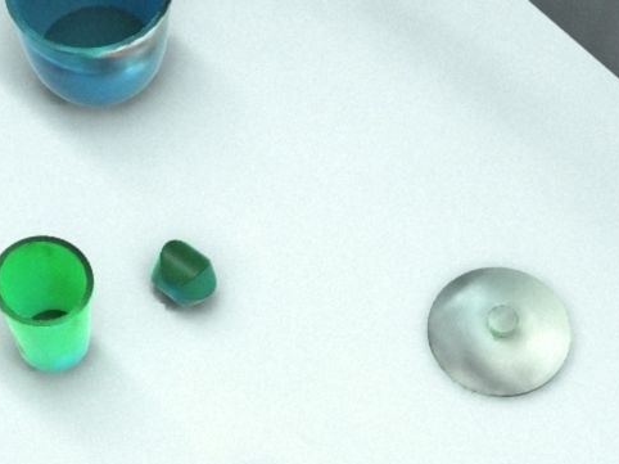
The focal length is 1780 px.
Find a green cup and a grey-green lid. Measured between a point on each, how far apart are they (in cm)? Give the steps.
Green cup: pixel (55, 293), depth ≈ 110.5 cm
Grey-green lid: pixel (516, 325), depth ≈ 110.9 cm
Difference in the image plane ≈ 28.8 cm
Depth difference = 110.9 − 110.5 = 0.4 cm
Distance = √(difference in the image plane² + depth difference²) = √(28.8² + 0.4²) = 28.8 cm
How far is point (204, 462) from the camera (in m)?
1.088
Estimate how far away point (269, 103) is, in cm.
118.9
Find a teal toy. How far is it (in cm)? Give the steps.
Location: (168, 271)
Edge pixels: (158, 255), (212, 294)
Apparent size = √((212 − 158)² + (294 − 255)²) = 67 px
True size ≈ 4.2 cm
Distance = focal length × true size ÷ apparent size = 1780 × 4.2 ÷ 67 = 111.6 cm
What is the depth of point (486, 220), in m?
1.159
